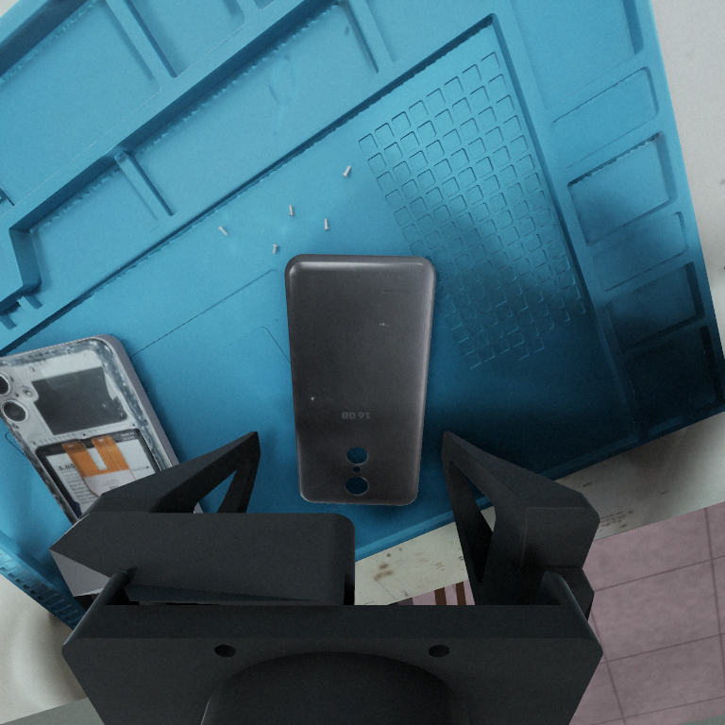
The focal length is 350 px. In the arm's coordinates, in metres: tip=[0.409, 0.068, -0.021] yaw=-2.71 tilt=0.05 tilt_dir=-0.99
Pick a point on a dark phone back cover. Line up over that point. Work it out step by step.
Dark phone back cover: pixel (387, 311)
Spot straight below the gripper: (352, 422)
Error right in the picture ~ 0.017 m
Error up in the picture ~ 0.061 m
Picture right, in the arm's axes = (cos(yaw), sin(yaw)) = (cos(-2.71), sin(-2.71)) = (-0.908, -0.418)
Picture up, in the arm's axes = (-sin(yaw), cos(yaw)) = (0.418, -0.908)
Move = error right * picture right + error up * picture up = 0.017 * (-0.908, -0.418) + 0.061 * (0.418, -0.908) = (0.010, -0.062) m
Goal = tip + move = (0.409, 0.068) + (0.010, -0.062) = (0.419, 0.006) m
Distance to move = sqrt(0.010**2 + (-0.062)**2) = 0.063 m
Lined up to begin with (within 0.02 m)? 0.063 >= 0.02, so no
